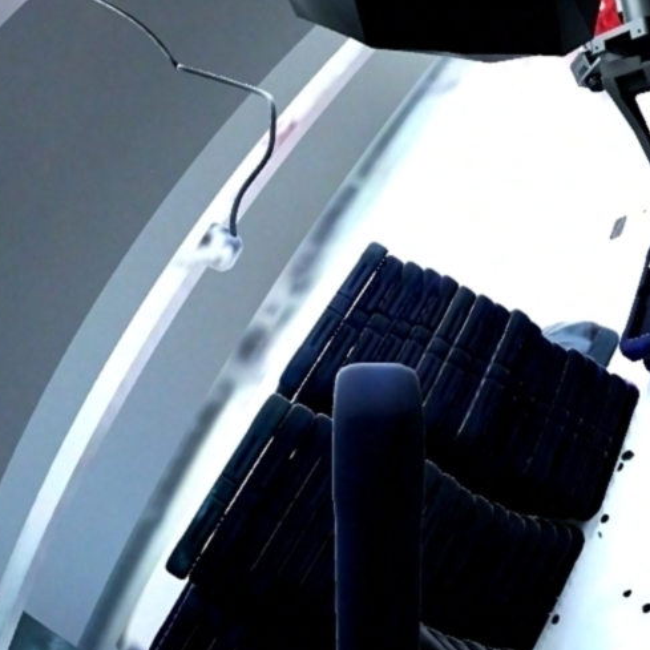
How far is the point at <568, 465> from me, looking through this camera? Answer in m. The point at <568, 465> sits about 0.387 metres away.
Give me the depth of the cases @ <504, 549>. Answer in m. Maybe 0.346 metres.
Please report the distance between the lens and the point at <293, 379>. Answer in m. 0.372 metres from the camera.
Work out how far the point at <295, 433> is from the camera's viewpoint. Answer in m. It's 0.327 metres away.
